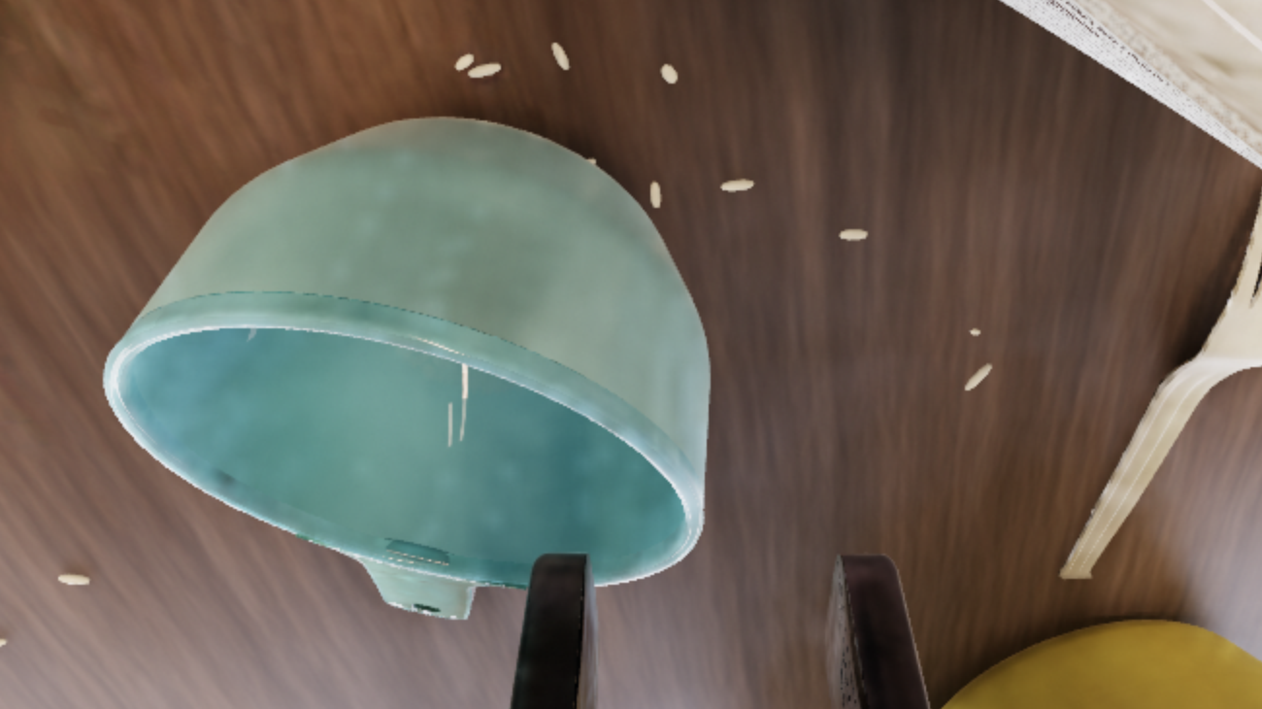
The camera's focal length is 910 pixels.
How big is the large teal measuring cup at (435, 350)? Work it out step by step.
True span ≈ 7.9 cm
Endpoints: (213, 214), (702, 513)
Apparent span = √((702 - 213)² + (513 - 214)²) = 573 px
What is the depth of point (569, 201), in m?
0.128
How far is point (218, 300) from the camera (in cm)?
10.9
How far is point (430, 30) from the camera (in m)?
0.161
